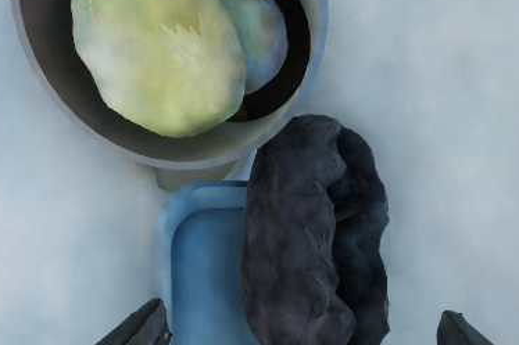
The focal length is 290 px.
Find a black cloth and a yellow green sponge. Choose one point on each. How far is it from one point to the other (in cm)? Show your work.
Black cloth: at (329, 226), depth: about 10.0 cm
Yellow green sponge: at (197, 51), depth: about 8.1 cm
Gap in the image plane: about 6.6 cm
Depth gap = 10.0 - 8.1 = 1.9 cm
Straight-line distance = sqrt(gap in the image plane^2 + depth gap^2) = sqrt(6.6^2 + 1.9^2) = 6.9 cm
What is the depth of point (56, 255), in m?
0.129
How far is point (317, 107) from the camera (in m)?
0.159
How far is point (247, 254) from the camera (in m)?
0.110
